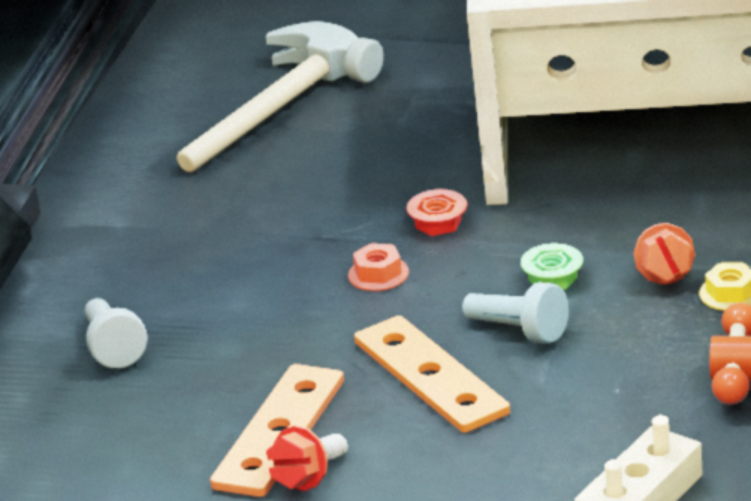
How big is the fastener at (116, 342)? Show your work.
Physical span ≈ 3.4 cm
Edge pixels: (115, 308), (118, 369)
Span in pixels = sqrt((118 - 115)^2 + (369 - 308)^2) = 61 px
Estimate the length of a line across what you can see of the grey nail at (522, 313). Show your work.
Physical span ≈ 5.9 cm
Edge pixels: (463, 313), (568, 313)
Span in pixels = 568 - 463 = 105 px
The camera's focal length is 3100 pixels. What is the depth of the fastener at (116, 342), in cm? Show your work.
Distance from the camera = focal length * physical span / span in pixels = 3100 * 3.4 / 61 = 172.8 cm
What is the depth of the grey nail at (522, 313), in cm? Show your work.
Distance from the camera = focal length * physical span / span in pixels = 3100 * 5.9 / 105 = 174.2 cm
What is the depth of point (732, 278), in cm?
169.3
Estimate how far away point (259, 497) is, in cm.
158.4
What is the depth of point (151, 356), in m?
1.702
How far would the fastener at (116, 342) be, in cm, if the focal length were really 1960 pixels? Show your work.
Distance from the camera = focal length * physical span / span in pixels = 1960 * 3.4 / 61 = 109.2 cm
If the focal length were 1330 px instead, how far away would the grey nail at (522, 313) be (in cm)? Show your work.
Distance from the camera = focal length * physical span / span in pixels = 1330 * 5.9 / 105 = 74.7 cm
